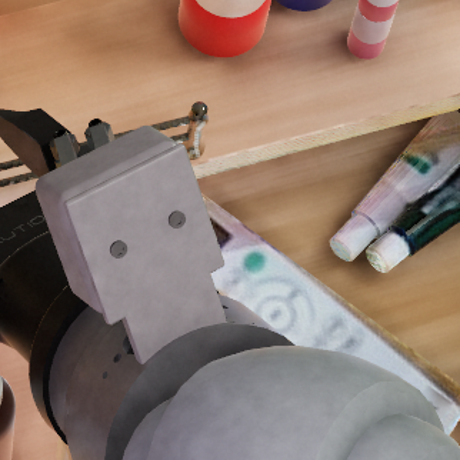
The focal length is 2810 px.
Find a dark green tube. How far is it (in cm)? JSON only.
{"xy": [426, 217], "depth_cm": 127.1}
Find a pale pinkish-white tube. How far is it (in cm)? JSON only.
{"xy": [430, 156], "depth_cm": 129.2}
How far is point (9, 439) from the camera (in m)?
1.186
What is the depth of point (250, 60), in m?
1.211
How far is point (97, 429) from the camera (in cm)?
84.1
